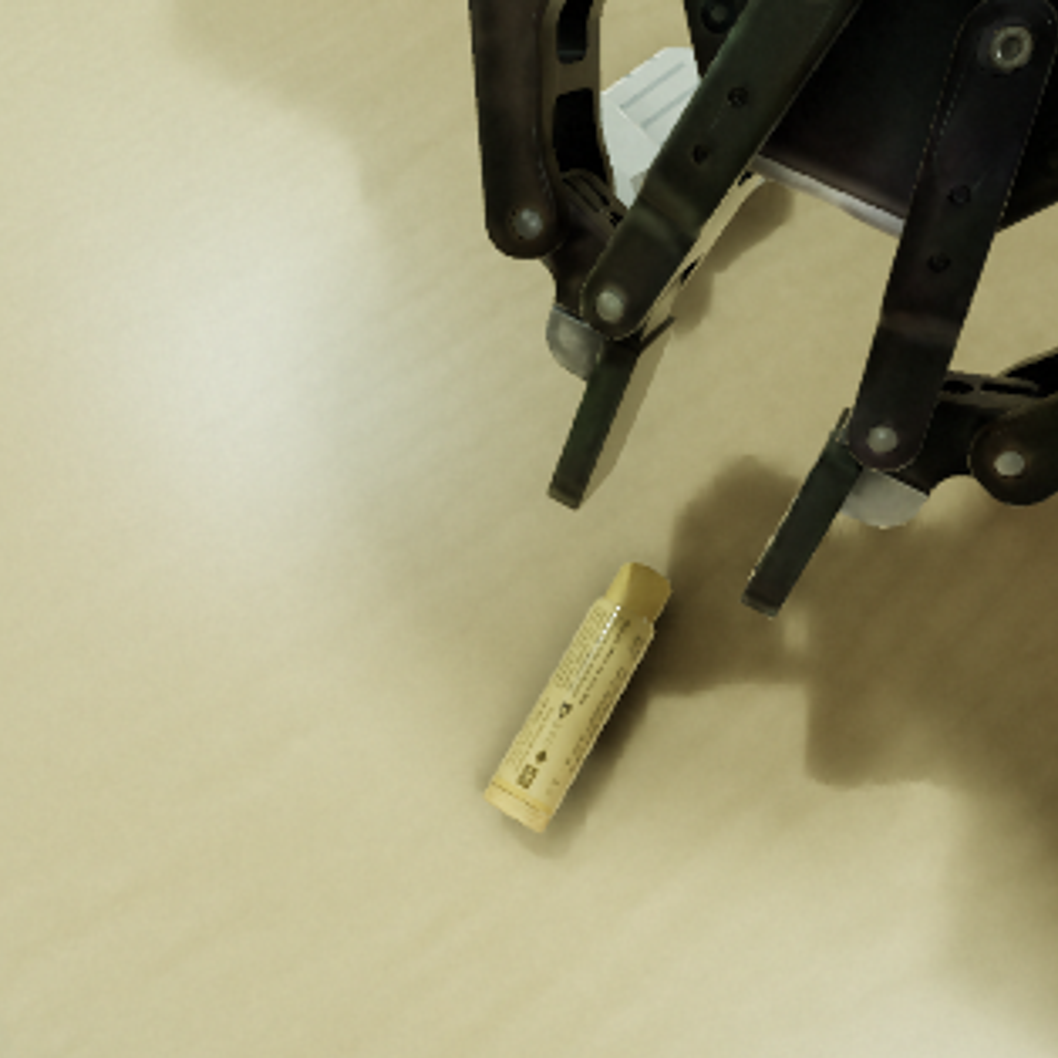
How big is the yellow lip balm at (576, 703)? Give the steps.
True size: about 6.4 cm
Edges: (512, 814), (654, 569)
Size in pixels = sqrt((654 - 512)^2 + (814 - 569)^2) = 283 px
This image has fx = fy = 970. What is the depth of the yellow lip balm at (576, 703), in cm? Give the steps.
Depth = focal length * true size / size in pixels = 970 * 6.4 / 283 = 21.9 cm
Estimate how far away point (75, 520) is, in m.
0.25
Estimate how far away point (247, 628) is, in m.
0.24
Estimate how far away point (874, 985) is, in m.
0.21
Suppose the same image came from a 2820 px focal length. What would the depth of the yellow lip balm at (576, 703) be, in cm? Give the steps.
Depth = focal length * true size / size in pixels = 2820 * 6.4 / 283 = 63.8 cm
